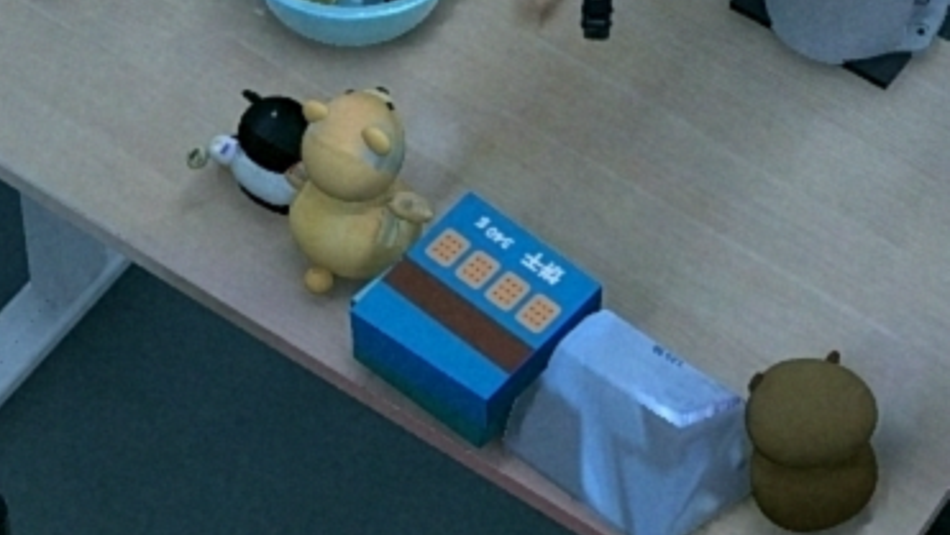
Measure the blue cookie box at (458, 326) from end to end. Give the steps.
Actual span: about 16.5 cm
Endpoints: (409, 381), (537, 240)
Apparent span = sqrt((537 - 409)^2 + (381 - 240)^2) = 190 px
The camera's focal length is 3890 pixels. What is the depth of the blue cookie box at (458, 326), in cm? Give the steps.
Distance = focal length * actual span / apparent span = 3890 * 16.5 / 190 = 337.8 cm
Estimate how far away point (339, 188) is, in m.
3.338
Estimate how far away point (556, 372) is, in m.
3.285
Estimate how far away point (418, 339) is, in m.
3.255
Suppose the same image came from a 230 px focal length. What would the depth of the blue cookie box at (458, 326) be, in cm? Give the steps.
Distance = focal length * actual span / apparent span = 230 * 16.5 / 190 = 20.0 cm
